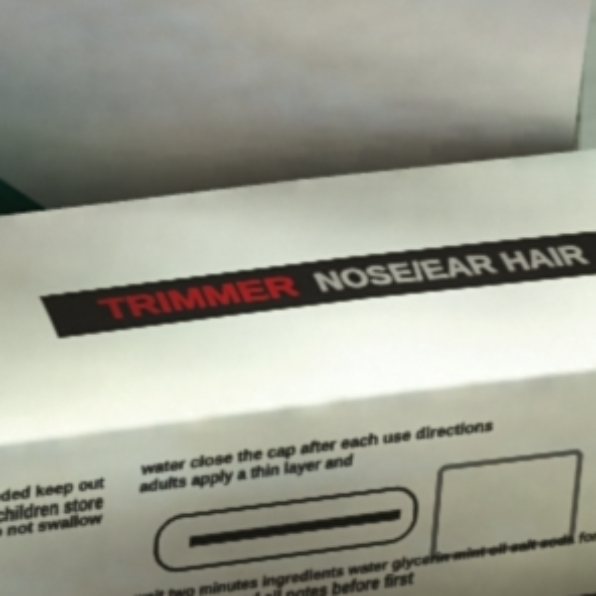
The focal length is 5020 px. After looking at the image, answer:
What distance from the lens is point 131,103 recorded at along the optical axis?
0.585 metres

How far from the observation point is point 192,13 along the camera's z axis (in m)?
0.577

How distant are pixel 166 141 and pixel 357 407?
5.8 cm

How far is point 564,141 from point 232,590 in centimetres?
7.3

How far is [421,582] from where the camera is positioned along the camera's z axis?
55.9cm

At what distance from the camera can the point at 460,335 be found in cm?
55.3

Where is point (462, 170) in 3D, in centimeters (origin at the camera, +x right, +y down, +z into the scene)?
(1.9, -1.5, 58.0)

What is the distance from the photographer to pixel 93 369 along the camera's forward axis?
1.778 feet

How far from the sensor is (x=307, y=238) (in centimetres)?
56.5

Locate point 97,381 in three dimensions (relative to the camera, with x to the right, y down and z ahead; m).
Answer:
(-0.022, 0.009, 0.540)

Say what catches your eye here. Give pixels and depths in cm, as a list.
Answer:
- small white box (403, 445): 54.8 cm

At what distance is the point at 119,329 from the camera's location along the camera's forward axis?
0.548 m

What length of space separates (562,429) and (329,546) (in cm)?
2.9

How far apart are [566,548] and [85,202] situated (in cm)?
7.4

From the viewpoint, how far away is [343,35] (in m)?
0.578
